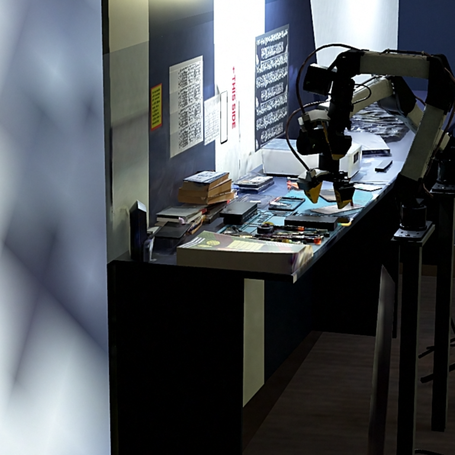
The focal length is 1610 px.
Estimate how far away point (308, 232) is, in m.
4.154
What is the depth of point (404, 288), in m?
4.164
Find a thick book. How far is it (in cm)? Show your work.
Pixel: (265, 259)
Edges: (176, 247), (311, 257)
Size in the image = √((311 − 176)² + (257 − 247)²) = 135 px
Physical size ≈ 32.9 cm
Distance = focal length × physical size / size in the image = 1610 × 32.9 / 135 = 392.4 cm
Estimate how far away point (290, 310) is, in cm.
557.6
